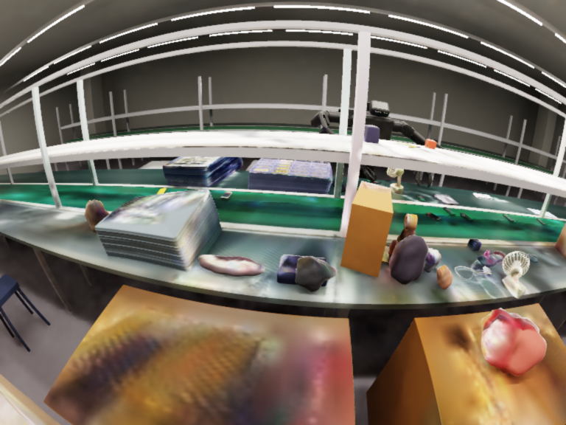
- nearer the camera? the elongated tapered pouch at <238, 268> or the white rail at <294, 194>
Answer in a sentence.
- In this photo, of the elongated tapered pouch at <238, 268> and the white rail at <294, 194>, the one closer to the camera is the elongated tapered pouch.
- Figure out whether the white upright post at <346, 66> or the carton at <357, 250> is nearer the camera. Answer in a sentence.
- Depth-wise, of the carton at <357, 250> and the white upright post at <346, 66>, the nearer is the carton.
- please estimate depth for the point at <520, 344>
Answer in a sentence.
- The range from the camera to the point at <520, 344> is 18.7 in.
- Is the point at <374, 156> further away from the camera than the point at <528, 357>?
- Yes.
